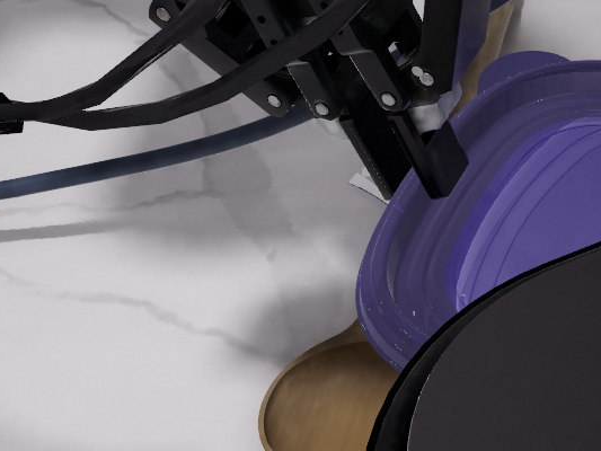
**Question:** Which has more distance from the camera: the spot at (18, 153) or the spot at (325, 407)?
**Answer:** spot at (18, 153)

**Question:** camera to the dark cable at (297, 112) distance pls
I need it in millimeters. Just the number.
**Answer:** 532

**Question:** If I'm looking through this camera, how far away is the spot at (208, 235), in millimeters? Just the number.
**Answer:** 587

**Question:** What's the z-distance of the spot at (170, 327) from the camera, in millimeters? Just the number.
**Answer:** 546

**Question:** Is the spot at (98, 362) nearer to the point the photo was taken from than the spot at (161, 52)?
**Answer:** no

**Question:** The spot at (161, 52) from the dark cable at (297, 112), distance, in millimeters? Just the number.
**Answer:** 288

